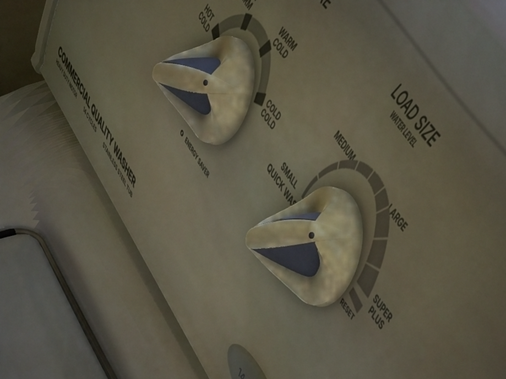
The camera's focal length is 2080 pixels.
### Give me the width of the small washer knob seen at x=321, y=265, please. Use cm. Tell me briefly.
In reality, the small washer knob seen at x=321, y=265 is 3.7 cm wide.

